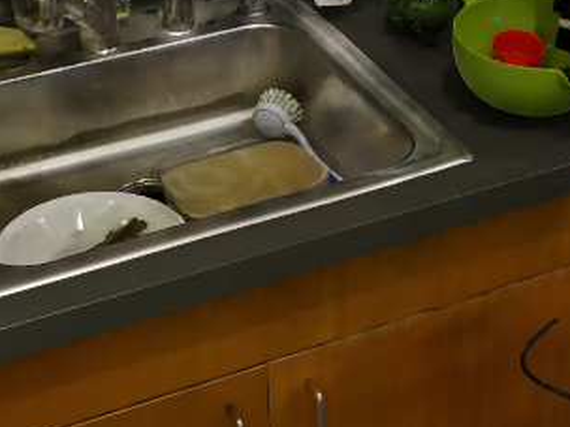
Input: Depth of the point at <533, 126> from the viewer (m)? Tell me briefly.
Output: Close to 1.67 m.
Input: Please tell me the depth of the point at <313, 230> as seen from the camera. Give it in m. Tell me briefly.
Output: Looks like 1.52 m.
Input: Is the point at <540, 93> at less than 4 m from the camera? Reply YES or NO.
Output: YES.
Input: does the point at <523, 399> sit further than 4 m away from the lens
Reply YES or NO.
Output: NO.
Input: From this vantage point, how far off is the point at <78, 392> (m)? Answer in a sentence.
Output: I'd say 1.51 m.
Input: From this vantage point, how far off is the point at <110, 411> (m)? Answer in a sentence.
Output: The camera is 1.54 m from the point at <110, 411>.
